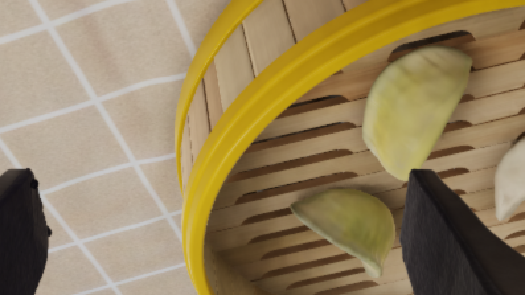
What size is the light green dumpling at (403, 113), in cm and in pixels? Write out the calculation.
Actual size ≈ 4.8 cm
Edges: (378, 159), (442, 45)
Size in the image = √((442 - 378)² + (159 - 45)²) = 131 px
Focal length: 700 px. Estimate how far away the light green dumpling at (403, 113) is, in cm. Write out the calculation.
Distance = focal length × actual size / size in the image = 700 × 4.8 / 131 = 25.6 cm
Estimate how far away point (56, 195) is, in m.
0.325
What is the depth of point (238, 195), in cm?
29.7
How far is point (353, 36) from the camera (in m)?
0.206
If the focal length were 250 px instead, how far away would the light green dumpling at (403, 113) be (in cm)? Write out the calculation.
Distance = focal length × actual size / size in the image = 250 × 4.8 / 131 = 9.2 cm
